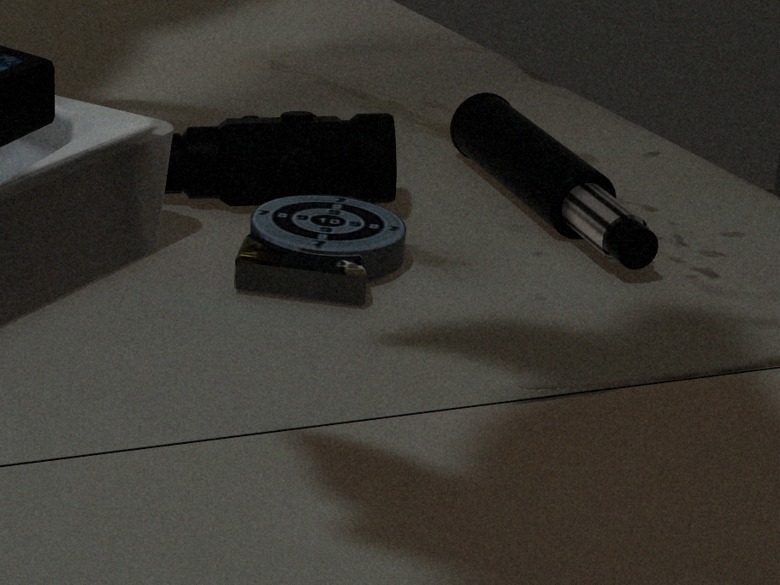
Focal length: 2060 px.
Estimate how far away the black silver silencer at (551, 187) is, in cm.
63.8
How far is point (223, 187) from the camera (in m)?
0.615
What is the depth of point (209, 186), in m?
0.616
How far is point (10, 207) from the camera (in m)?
0.515
